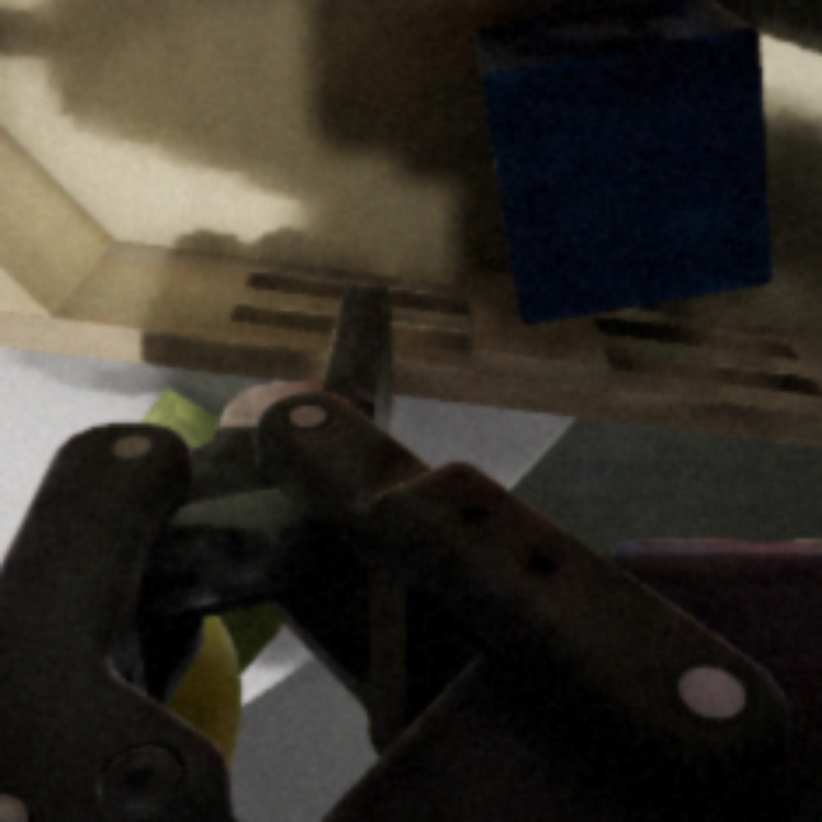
the blue cube at pixel [589, 117] how wide
a) 204 mm
b) 54 mm
c) 105 mm
d) 28 mm
b
